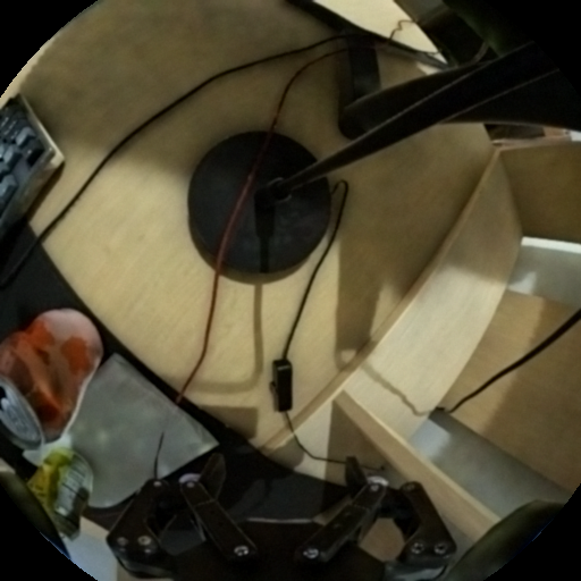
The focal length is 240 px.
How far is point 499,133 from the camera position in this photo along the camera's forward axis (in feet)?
2.420

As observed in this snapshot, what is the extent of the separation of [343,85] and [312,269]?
0.206 metres

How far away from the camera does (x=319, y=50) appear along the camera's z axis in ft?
0.589

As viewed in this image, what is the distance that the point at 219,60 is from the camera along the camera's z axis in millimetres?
152

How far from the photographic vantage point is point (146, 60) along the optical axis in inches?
4.97

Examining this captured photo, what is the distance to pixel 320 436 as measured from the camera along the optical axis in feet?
0.838

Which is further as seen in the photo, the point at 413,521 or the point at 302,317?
the point at 302,317

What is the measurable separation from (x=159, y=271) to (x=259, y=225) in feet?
0.303

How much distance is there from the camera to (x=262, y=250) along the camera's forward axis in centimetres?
18.8

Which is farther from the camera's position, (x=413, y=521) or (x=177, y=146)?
(x=177, y=146)

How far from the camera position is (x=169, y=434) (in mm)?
196

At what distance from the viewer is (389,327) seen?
262 millimetres

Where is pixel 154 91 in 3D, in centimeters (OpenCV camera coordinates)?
(-12.4, -18.3, 14.1)

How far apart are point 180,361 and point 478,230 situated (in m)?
0.453

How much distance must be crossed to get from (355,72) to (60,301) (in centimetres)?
36.7

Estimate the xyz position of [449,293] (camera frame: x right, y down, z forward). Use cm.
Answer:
(22.9, 0.4, 29.3)

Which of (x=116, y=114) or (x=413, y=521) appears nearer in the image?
(x=413, y=521)
